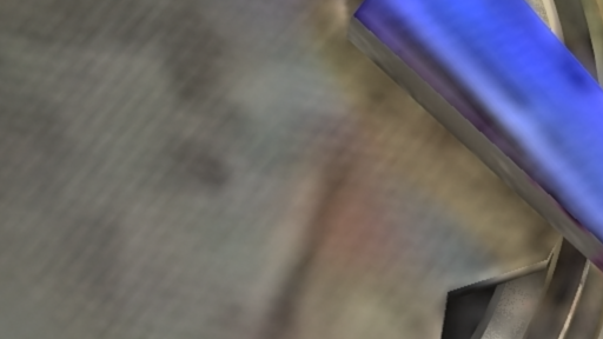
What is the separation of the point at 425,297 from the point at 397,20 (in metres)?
0.04

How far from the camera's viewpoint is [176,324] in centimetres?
31.9

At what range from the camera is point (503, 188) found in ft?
1.08

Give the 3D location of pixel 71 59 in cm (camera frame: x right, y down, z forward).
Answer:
(-2.9, -1.4, 33.2)

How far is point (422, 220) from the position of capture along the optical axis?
1.072ft

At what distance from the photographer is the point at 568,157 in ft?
1.06

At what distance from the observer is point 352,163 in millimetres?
329

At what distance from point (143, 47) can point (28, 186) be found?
0.02 m

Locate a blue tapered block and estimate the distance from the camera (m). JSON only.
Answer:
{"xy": [519, 100], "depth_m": 0.327}

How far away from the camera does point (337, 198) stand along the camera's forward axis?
327 millimetres

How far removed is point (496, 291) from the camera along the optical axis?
0.33 m

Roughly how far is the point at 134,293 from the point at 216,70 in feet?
0.10

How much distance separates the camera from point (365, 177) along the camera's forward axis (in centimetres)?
32.9

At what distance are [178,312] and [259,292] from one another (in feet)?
0.03

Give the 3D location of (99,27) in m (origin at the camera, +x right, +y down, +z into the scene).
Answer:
(-0.025, -0.018, 0.334)
